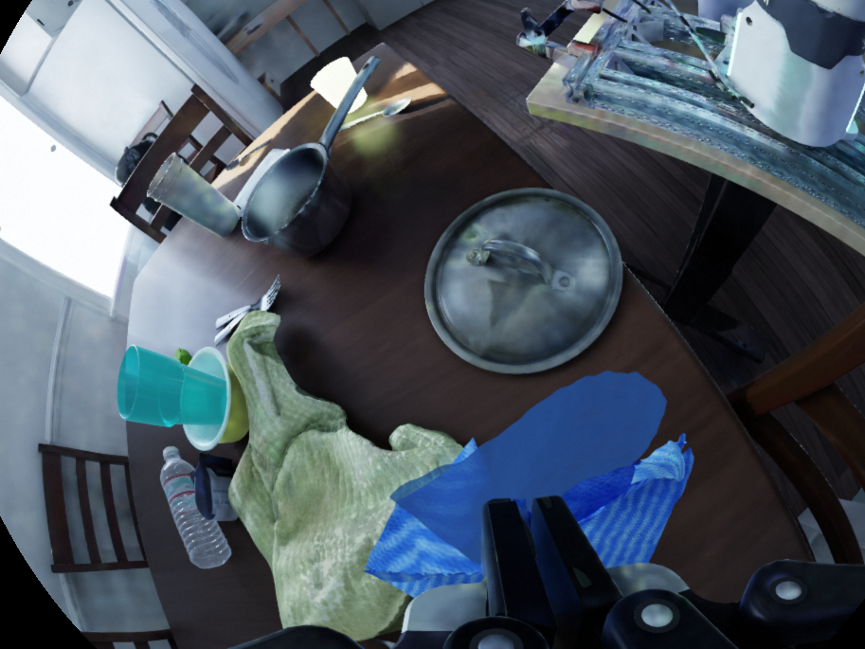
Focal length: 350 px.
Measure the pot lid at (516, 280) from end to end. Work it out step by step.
Real size ≈ 19.1 cm
Opposite edges: (425, 280), (622, 280)
Size in the image = 622 − 425 = 197 px
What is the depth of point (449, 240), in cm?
37.4
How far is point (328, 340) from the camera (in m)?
0.383
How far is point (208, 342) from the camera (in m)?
0.478
